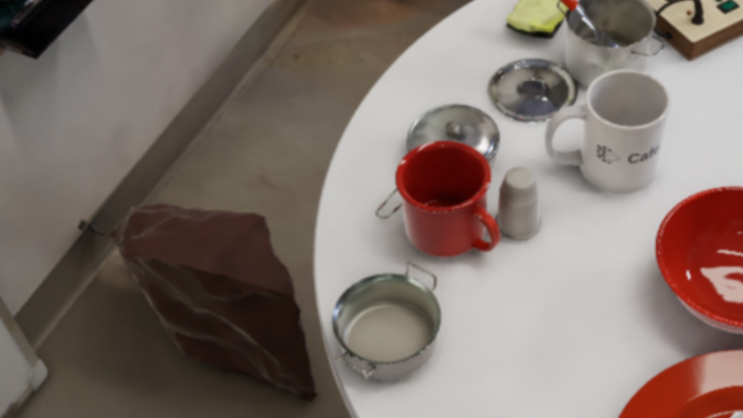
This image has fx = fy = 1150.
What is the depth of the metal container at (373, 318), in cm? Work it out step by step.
Real size: about 10.0 cm
Edges: (331, 326), (440, 317)
Size in the image = sqrt((440 - 331)^2 + (326 - 317)^2) = 109 px
Depth = focal length * real size / size in the image = 1150 * 10.0 / 109 = 105.5 cm
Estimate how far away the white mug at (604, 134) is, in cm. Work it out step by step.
Real size: about 12.0 cm
Edges: (595, 186), (616, 70)
Size in the image = sqrt((616 - 595)^2 + (186 - 70)^2) = 118 px
Depth = focal length * real size / size in the image = 1150 * 12.0 / 118 = 116.9 cm
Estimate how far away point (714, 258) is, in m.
1.10
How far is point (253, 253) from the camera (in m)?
1.65
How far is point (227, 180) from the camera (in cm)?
220.5
